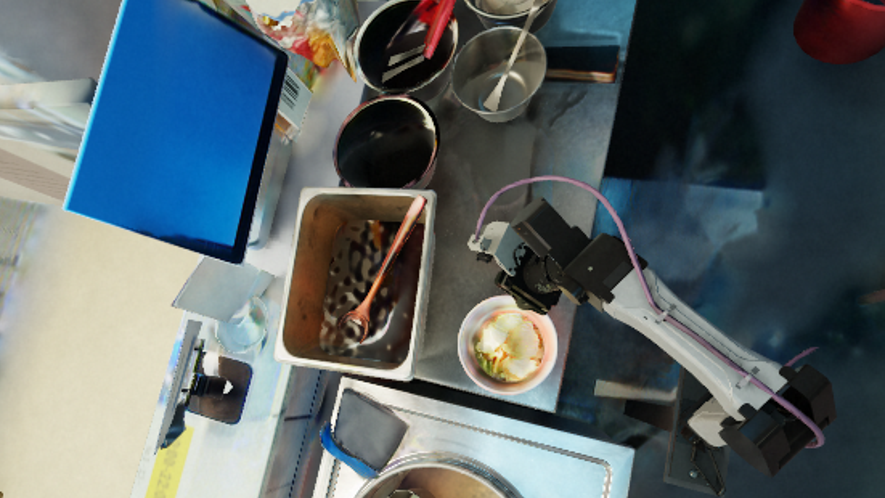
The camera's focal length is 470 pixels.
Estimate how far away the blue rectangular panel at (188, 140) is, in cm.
72.8
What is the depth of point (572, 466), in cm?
92.2
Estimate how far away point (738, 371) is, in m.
0.46
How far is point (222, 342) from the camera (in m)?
0.97
